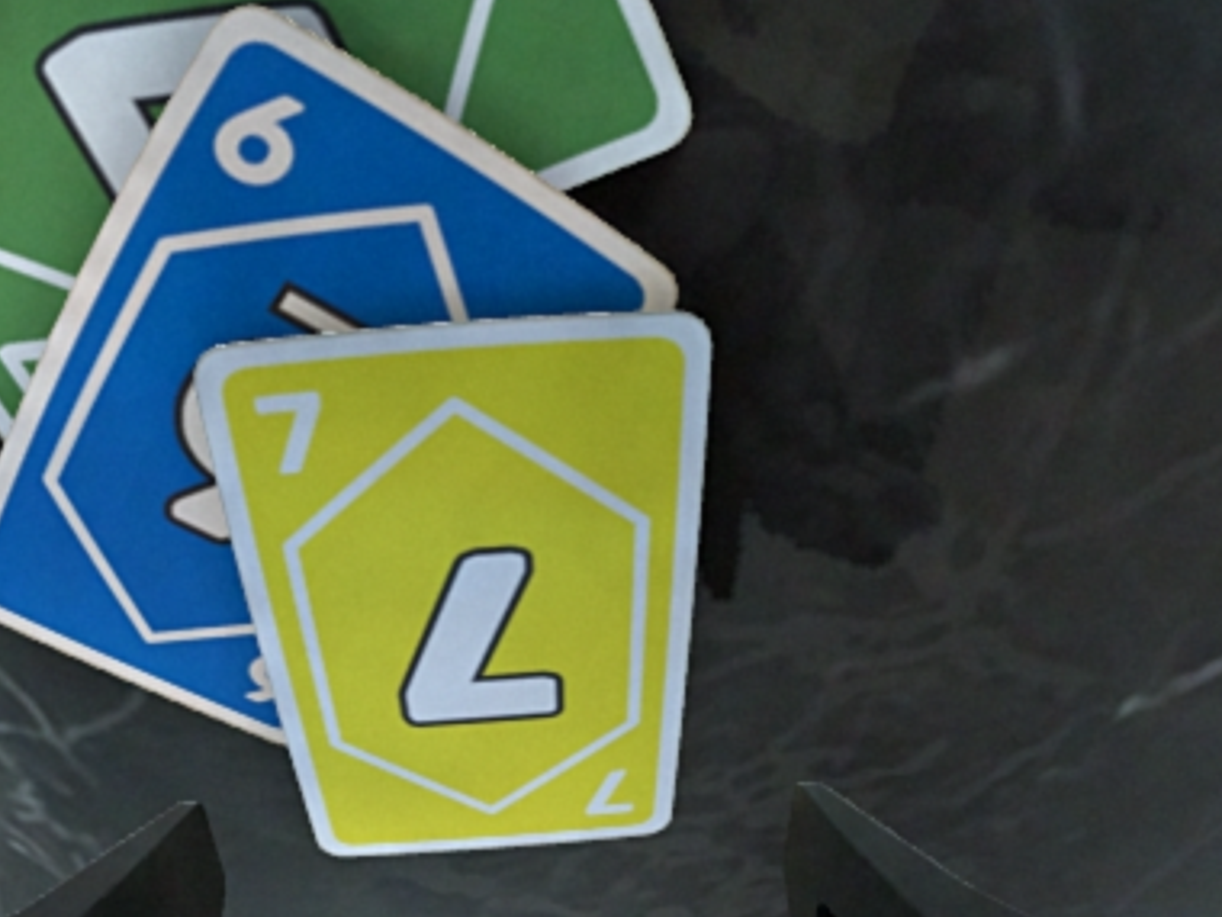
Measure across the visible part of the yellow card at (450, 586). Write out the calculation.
True span: about 5.6 cm
Opposite edges: (247, 601), (694, 569)
Span in pixels = sqrt((694 - 247)^2 + (601 - 569)^2) = 448 px
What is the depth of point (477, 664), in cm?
12.8
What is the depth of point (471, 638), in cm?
12.5
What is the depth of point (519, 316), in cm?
10.1
